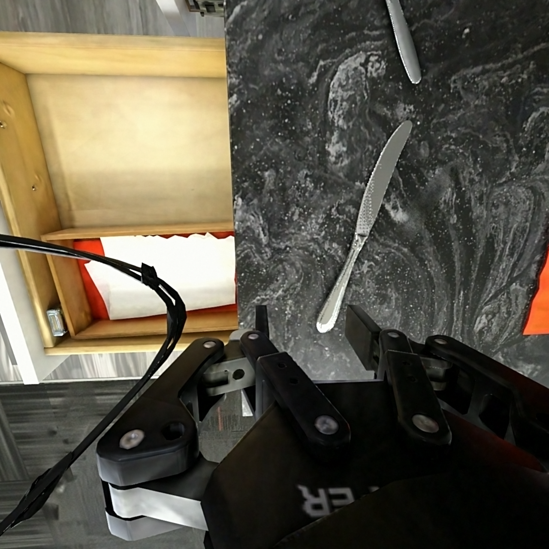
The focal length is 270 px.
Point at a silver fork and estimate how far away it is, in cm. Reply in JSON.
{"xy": [411, 60], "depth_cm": 24.0}
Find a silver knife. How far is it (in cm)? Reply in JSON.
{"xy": [328, 321], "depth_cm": 30.6}
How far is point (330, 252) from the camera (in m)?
0.294
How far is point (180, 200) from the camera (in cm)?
40.9
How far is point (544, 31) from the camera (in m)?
0.243
